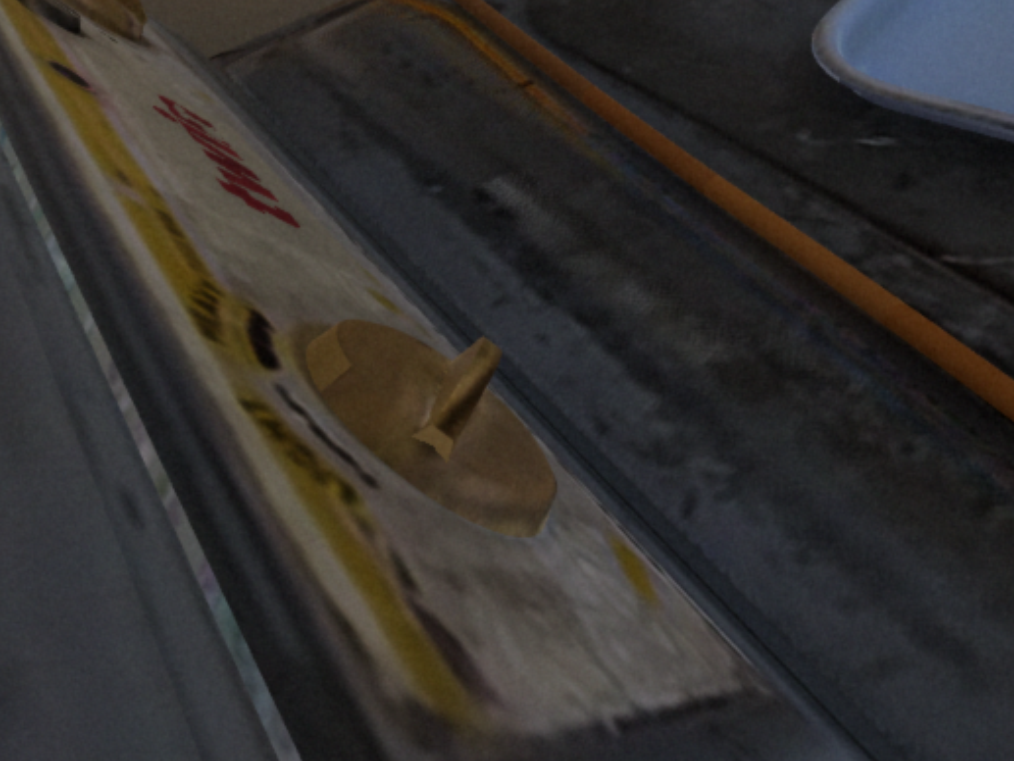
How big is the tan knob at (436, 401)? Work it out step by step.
True span ≈ 4.6 cm
Opposite edges: (339, 323), (554, 496)
Span in the image = sqrt((554 - 339)^2 + (496 - 323)^2) = 276 px
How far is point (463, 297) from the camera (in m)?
0.281
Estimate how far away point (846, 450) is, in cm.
21.3
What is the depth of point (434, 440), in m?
0.121
